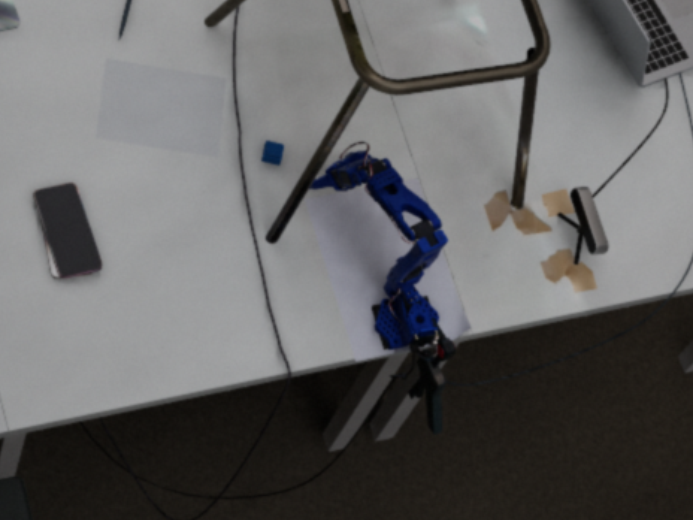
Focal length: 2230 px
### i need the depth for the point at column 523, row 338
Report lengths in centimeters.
461

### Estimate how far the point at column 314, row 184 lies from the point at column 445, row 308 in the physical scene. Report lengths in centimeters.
31

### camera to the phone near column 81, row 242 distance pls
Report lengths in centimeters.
365

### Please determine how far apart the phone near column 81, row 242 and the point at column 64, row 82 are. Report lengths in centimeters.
31

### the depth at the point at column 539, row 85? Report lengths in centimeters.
399

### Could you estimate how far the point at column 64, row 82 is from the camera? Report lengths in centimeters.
378

